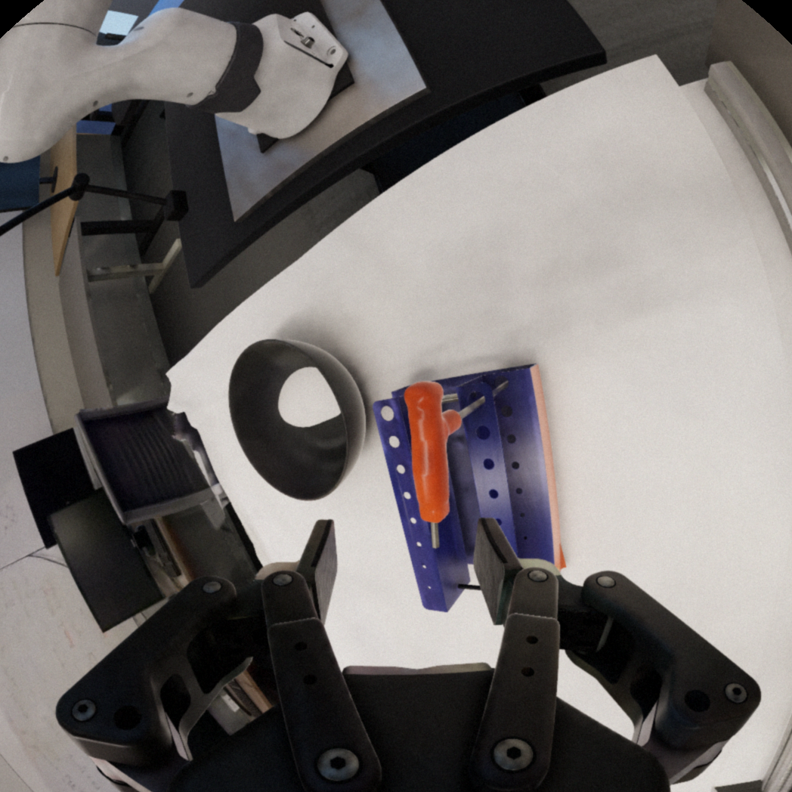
- What vertical jog, in the tool frame, puts the fingertips in line with the point at column 379, row 279?
- up: 0.132 meters
- What's the straight-line gap from fingertip to the black bowl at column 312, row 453?
- 0.316 meters
- How far apart sideways are the gripper tips and the point at column 328, row 487, and in what direction?
- left: 0.072 meters
- Aligning with the point at column 409, row 396. Lateral correction? Vertical correction?
- right: 0.003 meters, then up: 0.046 meters
- Give me the side offset to the point at column 379, row 279, measured from the fingertips.
- left: 0.017 meters
- How far is the point at column 328, row 487 in front of your fingers, counting only the direction they point?
- 0.243 meters
- The point at column 409, row 396: how far in front of the fingers, along the direction the hand points?
- 0.053 meters
